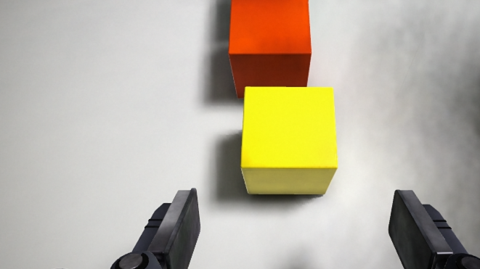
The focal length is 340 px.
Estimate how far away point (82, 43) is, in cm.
26.2
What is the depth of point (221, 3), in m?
0.278
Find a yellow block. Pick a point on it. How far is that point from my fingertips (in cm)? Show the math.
Where the fingertips would meet: at (294, 195), depth ≈ 14.6 cm
Yellow block: at (273, 163), depth ≈ 17.2 cm
Ahead = object depth - fingertip depth = 17.2 - 14.6 = 2.6 cm
Right of the fingertips ≈ -0.9 cm
Down from the fingertips ≈ -1.4 cm
Distance = √(ahead² + right² + down²) = √(2.6² + (-0.9)² + (-1.4)²) = 3.1 cm
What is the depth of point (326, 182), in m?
0.192
